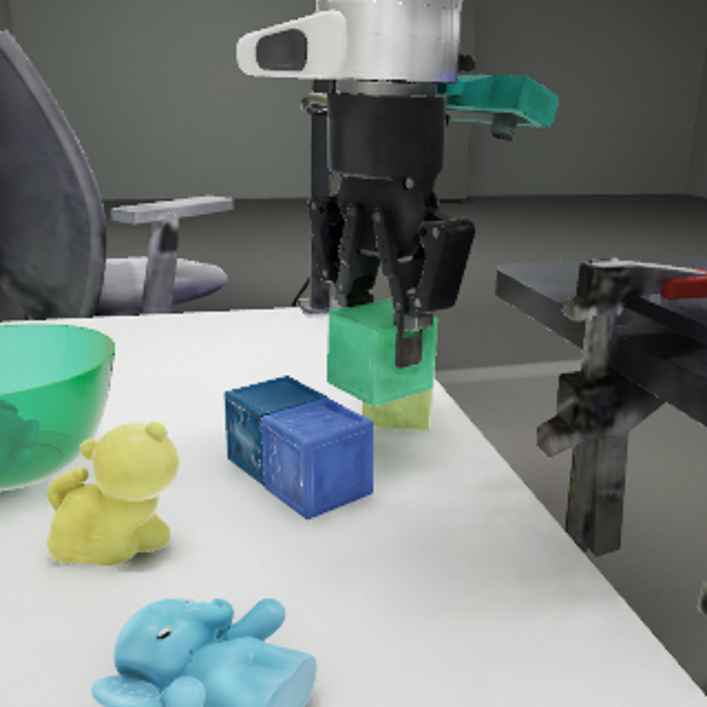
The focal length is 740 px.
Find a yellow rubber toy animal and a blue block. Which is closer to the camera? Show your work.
Yellow rubber toy animal: pixel (107, 529), depth ≈ 41.6 cm
Blue block: pixel (328, 476), depth ≈ 47.3 cm
Depths: 41.6 < 47.3
Closer to the camera: yellow rubber toy animal
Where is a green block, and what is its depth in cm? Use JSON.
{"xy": [356, 361], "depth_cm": 49.7}
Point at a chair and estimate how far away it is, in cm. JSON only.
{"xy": [56, 272], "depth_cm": 156.9}
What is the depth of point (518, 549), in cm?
44.9
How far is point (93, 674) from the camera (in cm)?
34.4
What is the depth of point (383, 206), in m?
0.472
